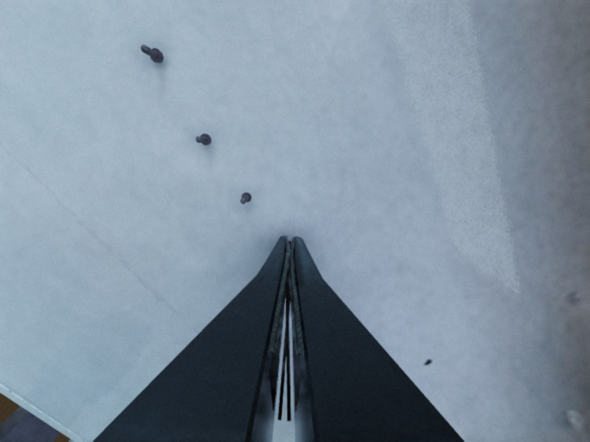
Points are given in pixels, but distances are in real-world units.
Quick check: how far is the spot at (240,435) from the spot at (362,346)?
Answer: 2.5 centimeters
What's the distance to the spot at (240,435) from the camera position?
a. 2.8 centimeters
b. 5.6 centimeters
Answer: a. 2.8 centimeters
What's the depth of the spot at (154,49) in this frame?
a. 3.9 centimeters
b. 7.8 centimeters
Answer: b. 7.8 centimeters
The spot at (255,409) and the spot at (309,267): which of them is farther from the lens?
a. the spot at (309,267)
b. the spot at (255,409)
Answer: a. the spot at (309,267)
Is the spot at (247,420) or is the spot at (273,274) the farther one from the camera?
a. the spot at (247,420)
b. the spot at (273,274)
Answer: b. the spot at (273,274)
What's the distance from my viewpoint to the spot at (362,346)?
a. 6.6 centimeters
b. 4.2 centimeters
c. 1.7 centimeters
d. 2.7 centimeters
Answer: b. 4.2 centimeters
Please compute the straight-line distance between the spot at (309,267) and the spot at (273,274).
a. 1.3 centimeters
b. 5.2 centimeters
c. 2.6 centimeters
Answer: a. 1.3 centimeters
